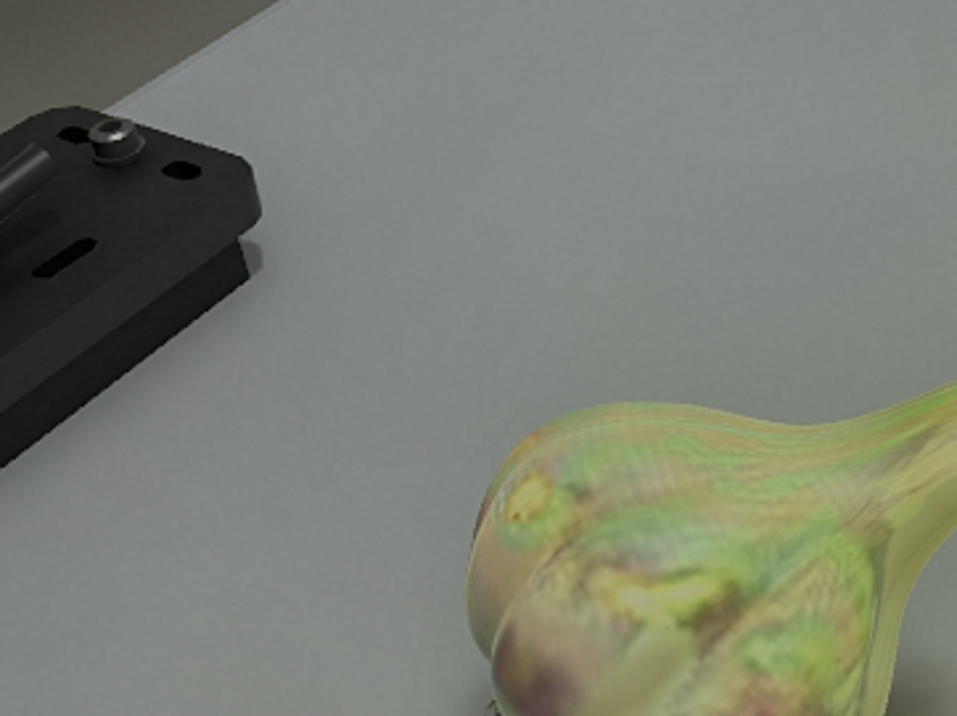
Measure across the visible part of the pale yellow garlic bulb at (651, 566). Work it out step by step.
Actual size ~ 6.2 cm
Edge pixels: (465, 581), (943, 543)
Apparent size = sqrt((943 - 465)**2 + (581 - 543)**2) = 480 px
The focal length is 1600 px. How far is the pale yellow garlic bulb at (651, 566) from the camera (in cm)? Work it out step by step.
Distance from the camera = focal length * actual size / apparent size = 1600 * 6.2 / 480 = 20.7 cm
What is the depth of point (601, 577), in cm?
19.2
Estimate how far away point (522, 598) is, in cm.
19.9
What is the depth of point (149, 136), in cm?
35.7
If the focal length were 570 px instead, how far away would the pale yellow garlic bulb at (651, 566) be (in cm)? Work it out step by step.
Distance from the camera = focal length * actual size / apparent size = 570 * 6.2 / 480 = 7.4 cm
